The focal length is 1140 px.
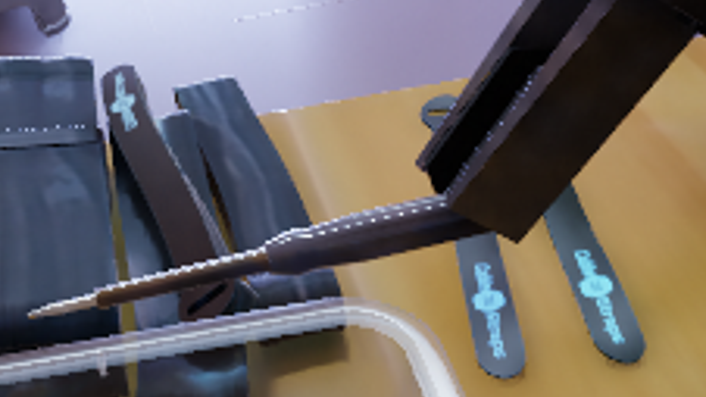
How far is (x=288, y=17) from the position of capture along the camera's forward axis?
175.7cm

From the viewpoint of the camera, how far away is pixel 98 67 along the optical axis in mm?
1656

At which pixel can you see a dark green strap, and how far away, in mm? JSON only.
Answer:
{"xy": [598, 289], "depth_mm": 502}

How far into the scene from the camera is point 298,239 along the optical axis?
0.30 meters

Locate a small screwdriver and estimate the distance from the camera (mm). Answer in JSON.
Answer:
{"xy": [382, 242], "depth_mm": 303}

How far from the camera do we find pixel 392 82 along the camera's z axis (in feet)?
5.24

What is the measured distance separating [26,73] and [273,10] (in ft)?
4.12

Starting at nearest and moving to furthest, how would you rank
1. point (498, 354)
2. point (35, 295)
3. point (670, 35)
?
point (670, 35), point (35, 295), point (498, 354)

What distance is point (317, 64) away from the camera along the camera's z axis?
5.393 feet

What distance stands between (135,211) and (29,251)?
8.8 cm

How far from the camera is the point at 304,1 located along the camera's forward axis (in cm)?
179.6

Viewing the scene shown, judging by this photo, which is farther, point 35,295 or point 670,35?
point 35,295

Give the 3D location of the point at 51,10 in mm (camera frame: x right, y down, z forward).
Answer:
(-468, -292, 1720)

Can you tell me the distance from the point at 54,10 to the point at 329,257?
1.53 metres

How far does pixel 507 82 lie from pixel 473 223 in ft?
0.12

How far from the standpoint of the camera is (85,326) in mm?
413

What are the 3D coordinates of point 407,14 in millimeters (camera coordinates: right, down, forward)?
(81, -280, 1751)

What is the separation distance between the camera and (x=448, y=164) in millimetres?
315
